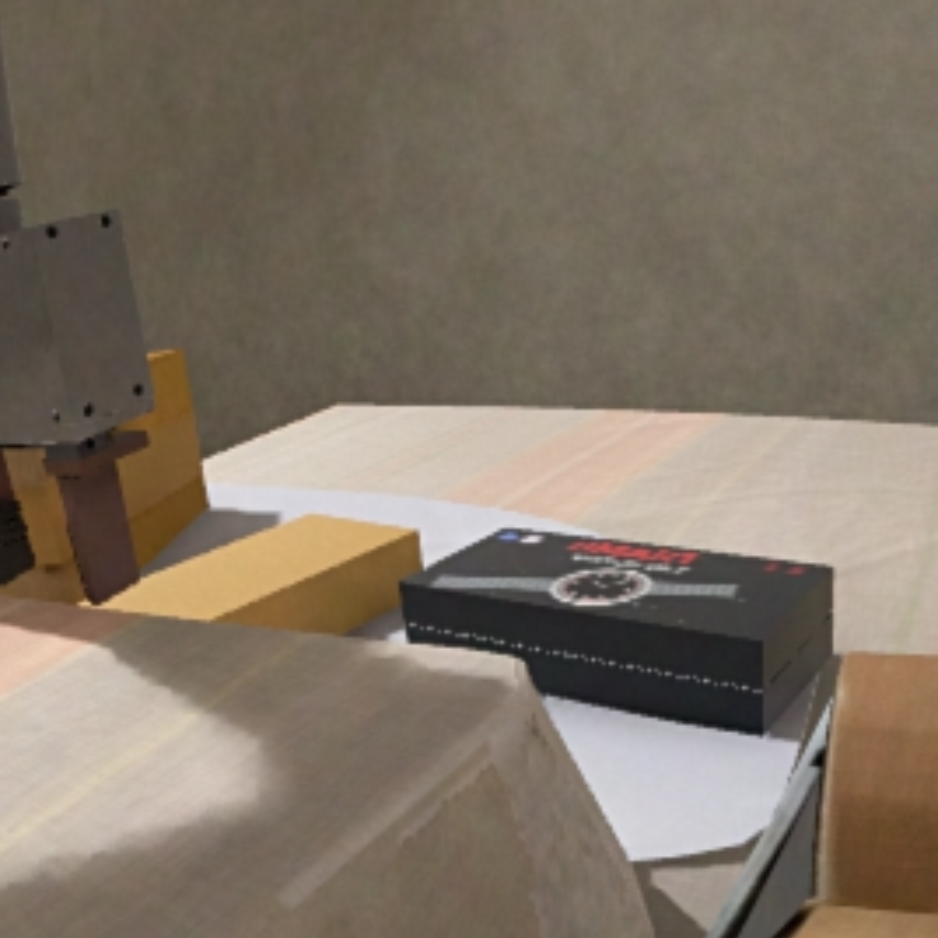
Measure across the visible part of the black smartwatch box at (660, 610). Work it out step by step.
Actual size: about 20.0 cm
Edge pixels: (403, 578), (815, 630)
Size in pixels = sqrt((815 - 403)^2 + (630 - 578)^2) = 415 px
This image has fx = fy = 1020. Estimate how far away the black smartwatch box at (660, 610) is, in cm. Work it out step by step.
Distance = focal length * actual size / size in pixels = 1020 * 20.0 / 415 = 49.2 cm
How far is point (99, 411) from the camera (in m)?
0.358
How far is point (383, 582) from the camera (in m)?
0.583
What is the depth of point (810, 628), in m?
0.442
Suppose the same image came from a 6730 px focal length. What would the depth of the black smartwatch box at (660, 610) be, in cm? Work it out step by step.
Distance = focal length * actual size / size in pixels = 6730 * 20.0 / 415 = 324.3 cm
